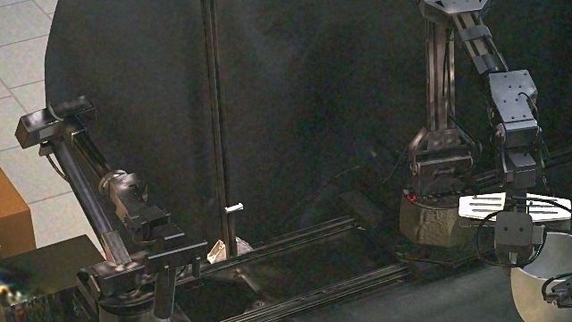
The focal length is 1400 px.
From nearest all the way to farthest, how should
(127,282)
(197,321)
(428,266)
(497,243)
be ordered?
(497,243) < (127,282) < (428,266) < (197,321)

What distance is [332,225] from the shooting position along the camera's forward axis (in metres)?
2.337

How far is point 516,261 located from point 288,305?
0.370 m

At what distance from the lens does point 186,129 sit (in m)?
2.180

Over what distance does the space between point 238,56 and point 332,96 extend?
261 millimetres

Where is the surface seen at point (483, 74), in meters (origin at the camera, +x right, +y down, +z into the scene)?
(0.269, -0.117, 1.899)

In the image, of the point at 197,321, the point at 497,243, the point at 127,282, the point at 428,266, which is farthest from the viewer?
the point at 197,321

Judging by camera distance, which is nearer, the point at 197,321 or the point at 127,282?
the point at 127,282

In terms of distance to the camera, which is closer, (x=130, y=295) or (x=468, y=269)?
(x=130, y=295)

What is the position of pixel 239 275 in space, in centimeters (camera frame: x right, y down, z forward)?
(-7.6, 18.4, 225.3)

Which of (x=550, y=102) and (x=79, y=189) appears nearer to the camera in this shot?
(x=79, y=189)

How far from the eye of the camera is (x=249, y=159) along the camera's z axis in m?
2.282

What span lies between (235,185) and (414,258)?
1.030 ft

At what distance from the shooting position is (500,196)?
1.923 metres

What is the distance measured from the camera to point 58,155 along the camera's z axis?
2.105m

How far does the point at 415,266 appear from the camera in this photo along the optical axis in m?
2.195

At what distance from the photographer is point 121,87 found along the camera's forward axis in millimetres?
2164

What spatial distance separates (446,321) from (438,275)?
10.3 cm

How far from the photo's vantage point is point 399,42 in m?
2.395

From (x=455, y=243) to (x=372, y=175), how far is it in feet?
0.720

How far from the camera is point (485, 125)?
2455 mm

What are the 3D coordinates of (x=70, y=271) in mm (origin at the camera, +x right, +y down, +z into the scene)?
(-377, 193, 2437)

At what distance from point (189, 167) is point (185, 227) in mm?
108
